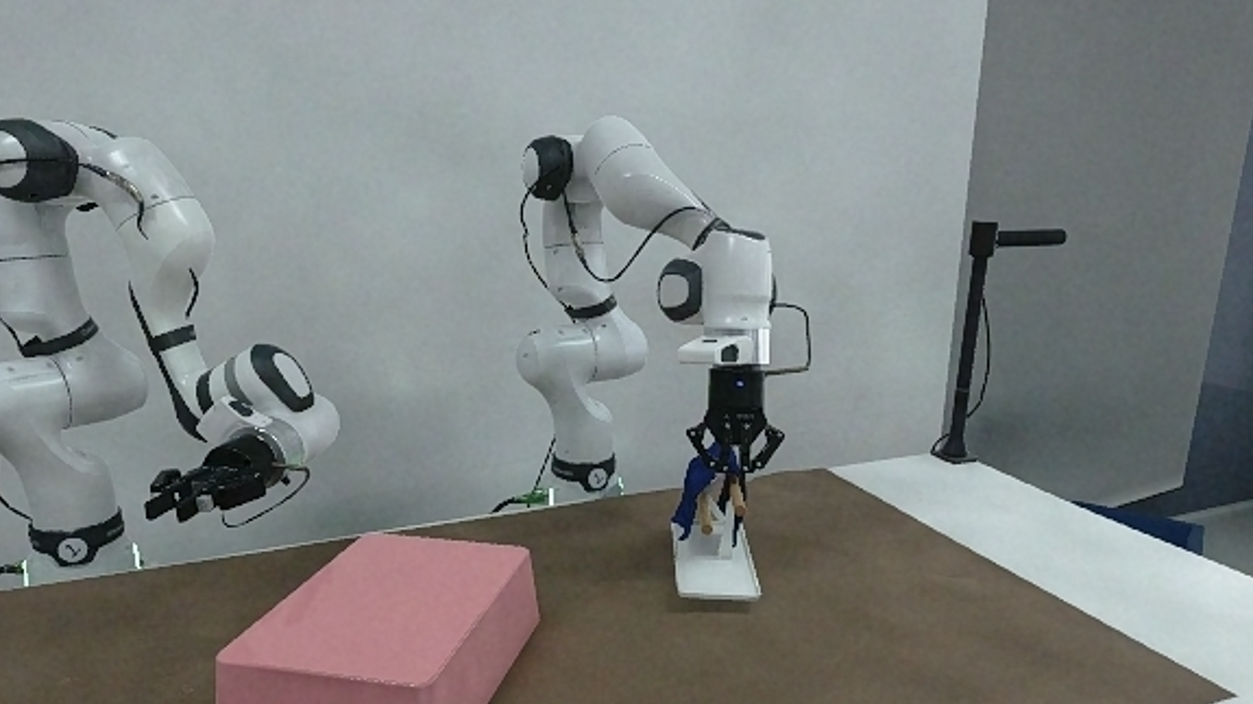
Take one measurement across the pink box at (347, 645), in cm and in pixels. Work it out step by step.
Actual size ≈ 27.4 cm
Edges: (248, 629), (507, 671)
Size in the image = √((507 - 248)² + (671 - 629)²) = 262 px
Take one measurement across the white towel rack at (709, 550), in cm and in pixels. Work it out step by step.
Actual size ≈ 14.6 cm
Edges: (701, 492), (720, 598)
Size in the image = √((720 - 701)² + (598 - 492)²) = 108 px
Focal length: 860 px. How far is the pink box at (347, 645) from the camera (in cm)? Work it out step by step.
Distance from the camera = focal length · actual size / size in the image = 860 · 27.4 / 262 = 89.9 cm
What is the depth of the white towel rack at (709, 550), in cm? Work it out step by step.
Distance from the camera = focal length · actual size / size in the image = 860 · 14.6 / 108 = 116.3 cm
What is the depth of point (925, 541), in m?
1.371
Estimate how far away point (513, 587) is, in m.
1.013
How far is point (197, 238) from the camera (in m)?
1.169
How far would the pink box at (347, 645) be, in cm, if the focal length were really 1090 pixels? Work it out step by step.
Distance from the camera = focal length · actual size / size in the image = 1090 · 27.4 / 262 = 114.0 cm
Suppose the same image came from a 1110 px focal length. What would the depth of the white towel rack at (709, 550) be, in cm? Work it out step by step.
Distance from the camera = focal length · actual size / size in the image = 1110 · 14.6 / 108 = 150.1 cm
